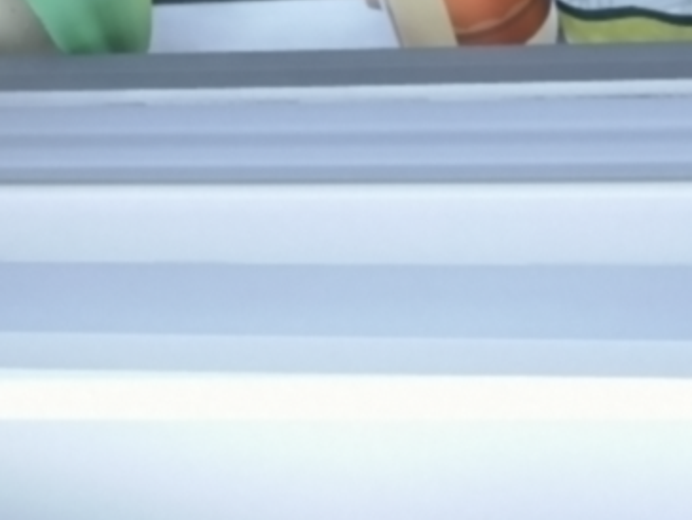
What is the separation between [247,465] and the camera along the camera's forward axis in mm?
1281

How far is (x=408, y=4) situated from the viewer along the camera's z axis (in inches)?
48.27

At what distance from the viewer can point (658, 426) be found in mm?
1195

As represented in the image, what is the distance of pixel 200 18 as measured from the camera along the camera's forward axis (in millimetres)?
1342

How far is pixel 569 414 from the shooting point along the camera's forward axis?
3.728 ft

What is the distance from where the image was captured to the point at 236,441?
1.271 metres

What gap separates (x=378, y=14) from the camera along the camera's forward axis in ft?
4.299

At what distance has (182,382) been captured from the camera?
1183 millimetres

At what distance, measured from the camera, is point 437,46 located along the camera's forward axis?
4.054 ft
